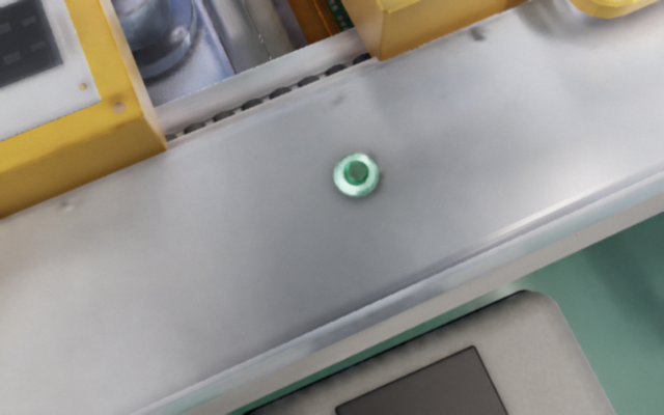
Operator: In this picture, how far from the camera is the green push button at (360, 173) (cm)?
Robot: Roughly 29.1 cm.
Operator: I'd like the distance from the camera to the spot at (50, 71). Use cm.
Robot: Roughly 27.7 cm.
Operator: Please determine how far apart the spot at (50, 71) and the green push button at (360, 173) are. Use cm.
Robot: Roughly 14.3 cm.
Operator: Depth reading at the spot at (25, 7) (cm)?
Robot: Roughly 28.6 cm.
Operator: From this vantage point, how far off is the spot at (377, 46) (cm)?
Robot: Roughly 31.5 cm.
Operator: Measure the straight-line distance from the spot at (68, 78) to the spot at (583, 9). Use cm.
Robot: Roughly 23.3 cm.
